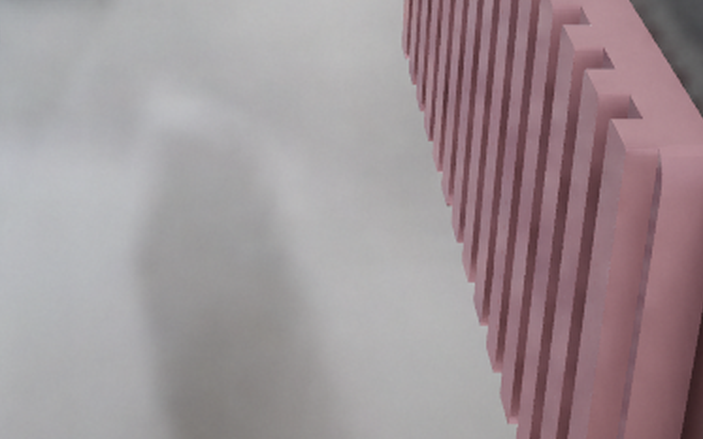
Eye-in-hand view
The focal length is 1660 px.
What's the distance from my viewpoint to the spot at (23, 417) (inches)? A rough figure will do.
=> 6 inches
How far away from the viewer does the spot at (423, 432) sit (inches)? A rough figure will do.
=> 6 inches
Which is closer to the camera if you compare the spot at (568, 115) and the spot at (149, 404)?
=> The spot at (568, 115)
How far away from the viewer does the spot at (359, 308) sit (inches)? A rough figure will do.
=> 6 inches
